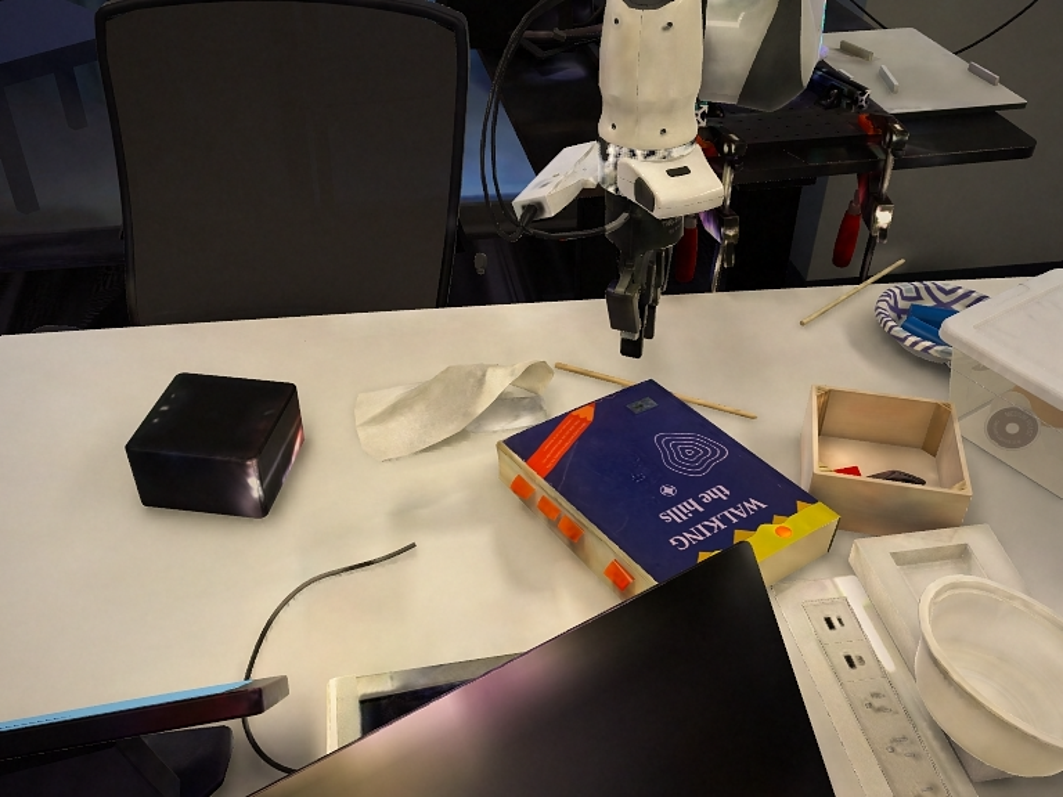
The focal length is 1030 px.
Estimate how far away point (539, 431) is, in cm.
94.2
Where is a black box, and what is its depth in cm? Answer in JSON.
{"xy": [194, 462], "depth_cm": 87.7}
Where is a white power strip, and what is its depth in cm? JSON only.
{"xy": [871, 703], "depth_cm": 76.6}
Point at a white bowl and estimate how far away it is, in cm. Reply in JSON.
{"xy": [980, 657], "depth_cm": 77.0}
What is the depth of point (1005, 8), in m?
2.178
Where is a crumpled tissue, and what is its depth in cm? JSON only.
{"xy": [378, 422], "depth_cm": 101.0}
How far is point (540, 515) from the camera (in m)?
0.914
